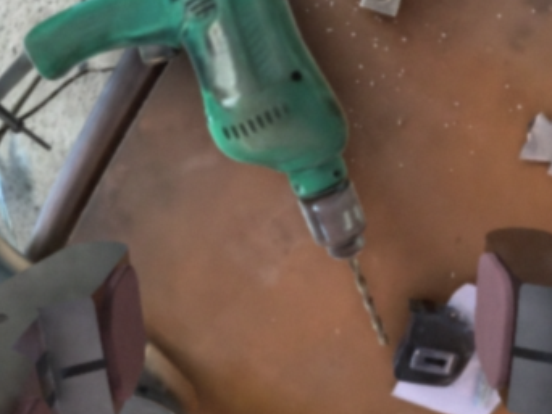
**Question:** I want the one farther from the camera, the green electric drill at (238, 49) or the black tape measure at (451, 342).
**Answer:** The farther one is the black tape measure.

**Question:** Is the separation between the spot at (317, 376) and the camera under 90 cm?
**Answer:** yep

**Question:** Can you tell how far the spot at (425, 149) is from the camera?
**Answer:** Its depth is about 43.6 cm.

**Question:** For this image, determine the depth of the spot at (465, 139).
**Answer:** 42.7 cm.

